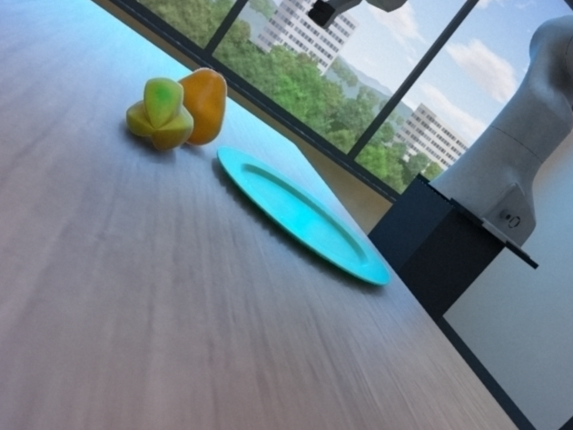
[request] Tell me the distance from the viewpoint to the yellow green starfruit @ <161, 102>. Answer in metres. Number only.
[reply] 0.426
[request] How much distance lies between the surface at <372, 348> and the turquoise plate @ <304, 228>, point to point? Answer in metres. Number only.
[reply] 0.192
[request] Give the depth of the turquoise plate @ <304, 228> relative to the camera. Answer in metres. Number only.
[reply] 0.557
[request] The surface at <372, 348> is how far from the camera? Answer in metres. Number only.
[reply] 0.393
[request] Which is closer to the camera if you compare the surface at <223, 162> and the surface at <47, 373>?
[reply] surface at <47, 373>
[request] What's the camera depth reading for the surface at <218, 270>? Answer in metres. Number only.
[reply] 0.328
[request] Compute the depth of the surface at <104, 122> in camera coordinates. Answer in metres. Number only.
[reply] 0.432
